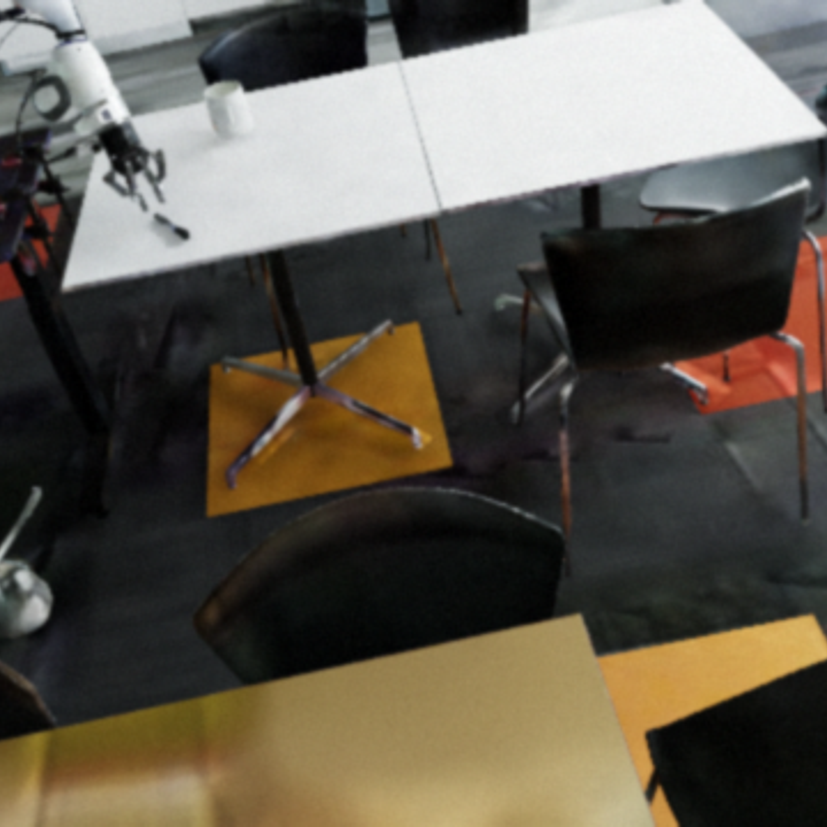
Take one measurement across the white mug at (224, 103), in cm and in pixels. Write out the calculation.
Actual size ≈ 13.9 cm
Opposite edges: (218, 82), (236, 137)
Size in pixels = √((236 - 218)² + (137 - 82)²) = 58 px
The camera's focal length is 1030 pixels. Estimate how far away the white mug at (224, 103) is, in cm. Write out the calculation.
Distance from the camera = focal length · actual size / size in pixels = 1030 · 13.9 / 58 = 246.8 cm
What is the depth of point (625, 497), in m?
2.340
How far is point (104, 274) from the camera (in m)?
2.035
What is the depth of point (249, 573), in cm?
130.5
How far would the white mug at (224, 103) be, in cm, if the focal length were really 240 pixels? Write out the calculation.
Distance from the camera = focal length · actual size / size in pixels = 240 · 13.9 / 58 = 57.5 cm
